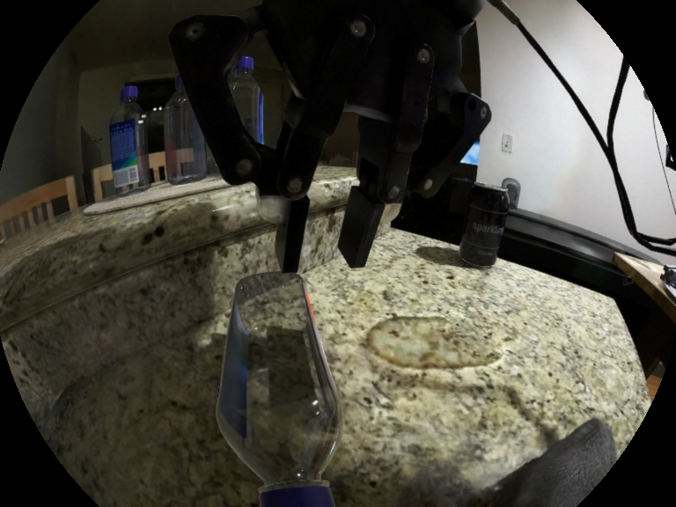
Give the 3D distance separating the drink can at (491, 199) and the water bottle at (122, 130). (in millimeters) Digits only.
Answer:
539
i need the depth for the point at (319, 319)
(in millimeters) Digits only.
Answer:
225
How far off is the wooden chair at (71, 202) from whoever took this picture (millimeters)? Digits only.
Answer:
405
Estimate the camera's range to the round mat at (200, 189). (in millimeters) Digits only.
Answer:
224
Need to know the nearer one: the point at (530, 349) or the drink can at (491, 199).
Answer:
point at (530, 349)
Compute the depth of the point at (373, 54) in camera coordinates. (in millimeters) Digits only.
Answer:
60
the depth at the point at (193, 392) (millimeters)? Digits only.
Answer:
136
